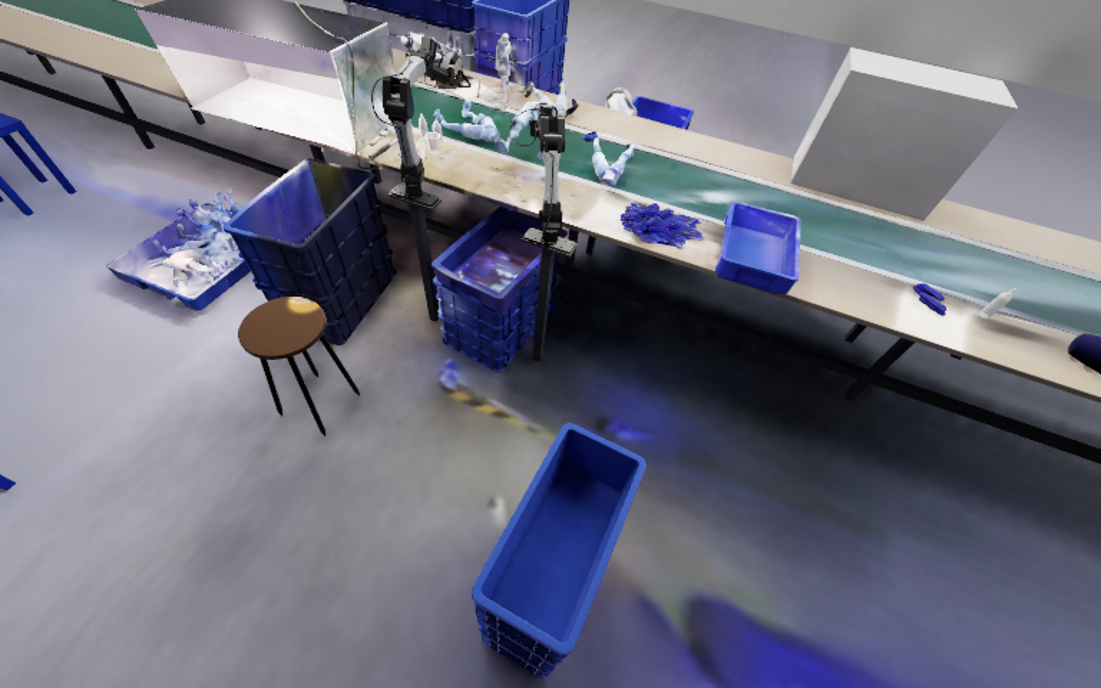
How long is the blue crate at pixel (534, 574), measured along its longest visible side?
0.55 meters.
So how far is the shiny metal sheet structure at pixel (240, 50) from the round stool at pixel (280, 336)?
1.27 meters.
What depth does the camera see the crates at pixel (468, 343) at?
2.32 meters.
